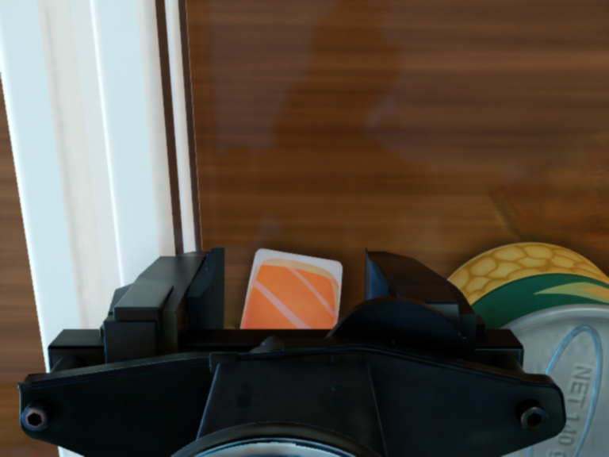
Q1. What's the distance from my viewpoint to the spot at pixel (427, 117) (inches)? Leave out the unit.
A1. 7.9

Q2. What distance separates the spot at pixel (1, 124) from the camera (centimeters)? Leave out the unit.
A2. 20.6

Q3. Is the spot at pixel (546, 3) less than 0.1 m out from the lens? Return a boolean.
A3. false

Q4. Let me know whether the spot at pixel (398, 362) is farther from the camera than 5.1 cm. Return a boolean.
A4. true

